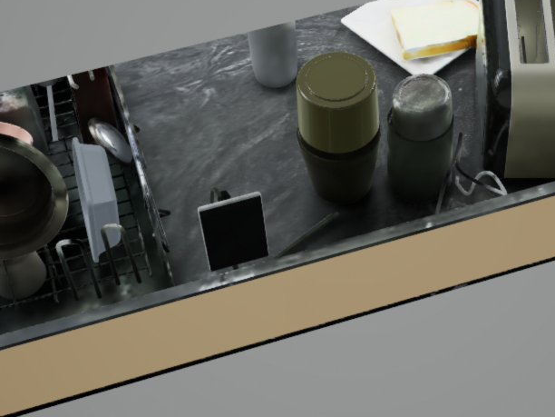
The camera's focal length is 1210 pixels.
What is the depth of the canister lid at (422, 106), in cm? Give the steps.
Real size ≈ 8.9 cm
Opposite edges: (422, 73), (422, 140)
Apparent size = 140 − 73 = 67 px
Distance from the camera = focal length × real size / apparent size = 1210 × 8.9 / 67 = 160.7 cm
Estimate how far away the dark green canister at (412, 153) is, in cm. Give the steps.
Real size ≈ 8.7 cm
Opposite edges: (387, 153), (452, 153)
Apparent size = 452 − 387 = 65 px
Distance from the camera = focal length × real size / apparent size = 1210 × 8.7 / 65 = 162.0 cm
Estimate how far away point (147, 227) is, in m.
1.617
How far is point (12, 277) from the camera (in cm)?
148.3
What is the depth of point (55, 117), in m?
1.755
